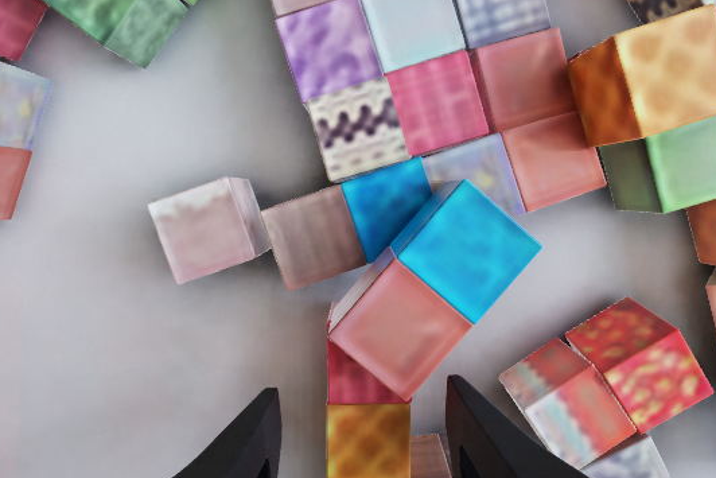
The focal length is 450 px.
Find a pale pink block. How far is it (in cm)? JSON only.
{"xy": [197, 217], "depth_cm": 10.5}
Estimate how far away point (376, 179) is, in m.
0.10
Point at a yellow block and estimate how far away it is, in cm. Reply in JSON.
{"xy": [672, 78], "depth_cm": 8.4}
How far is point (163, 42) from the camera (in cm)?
12.2
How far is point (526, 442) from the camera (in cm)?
7.2
